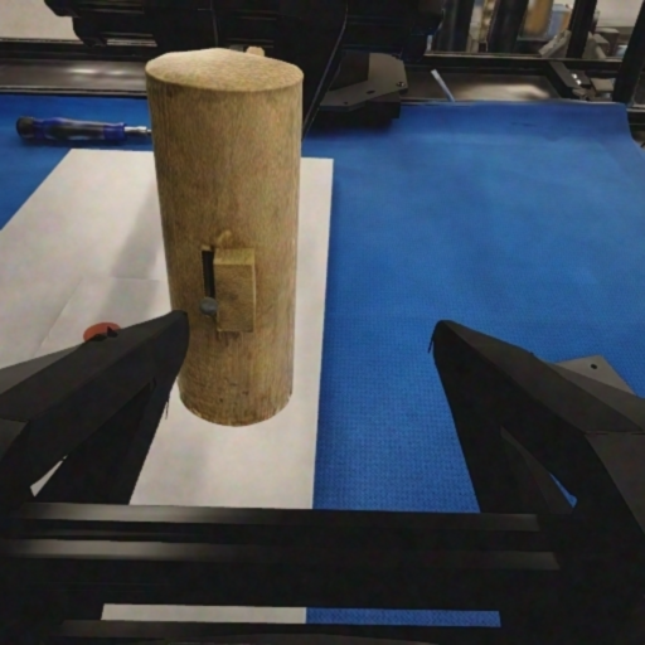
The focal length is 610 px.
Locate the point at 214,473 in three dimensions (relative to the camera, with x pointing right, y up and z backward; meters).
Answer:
(-0.046, -0.065, -0.264)

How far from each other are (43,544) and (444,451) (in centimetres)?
23.5

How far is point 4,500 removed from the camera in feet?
0.279

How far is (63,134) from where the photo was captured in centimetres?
55.5

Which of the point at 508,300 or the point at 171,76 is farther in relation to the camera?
the point at 508,300

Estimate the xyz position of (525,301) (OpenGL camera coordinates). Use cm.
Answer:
(12.9, 1.3, -39.0)

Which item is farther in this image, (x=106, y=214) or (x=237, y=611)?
(x=106, y=214)

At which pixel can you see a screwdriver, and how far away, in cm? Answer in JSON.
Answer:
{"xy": [87, 129], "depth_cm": 55.5}

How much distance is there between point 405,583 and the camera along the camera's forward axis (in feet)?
0.291

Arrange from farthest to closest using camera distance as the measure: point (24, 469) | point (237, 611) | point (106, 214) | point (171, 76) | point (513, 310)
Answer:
point (106, 214)
point (513, 310)
point (237, 611)
point (171, 76)
point (24, 469)

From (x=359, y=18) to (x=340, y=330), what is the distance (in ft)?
0.582

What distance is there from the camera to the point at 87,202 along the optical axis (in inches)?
17.59

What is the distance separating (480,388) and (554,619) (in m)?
0.046

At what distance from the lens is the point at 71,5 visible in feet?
0.745

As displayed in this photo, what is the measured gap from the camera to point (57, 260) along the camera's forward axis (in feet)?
1.272

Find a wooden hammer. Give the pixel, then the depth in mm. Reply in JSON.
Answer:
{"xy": [236, 253], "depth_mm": 176}

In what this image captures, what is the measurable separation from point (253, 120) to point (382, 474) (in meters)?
0.181

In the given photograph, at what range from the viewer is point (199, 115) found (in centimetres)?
15.7

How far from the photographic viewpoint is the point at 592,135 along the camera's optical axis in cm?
59.4
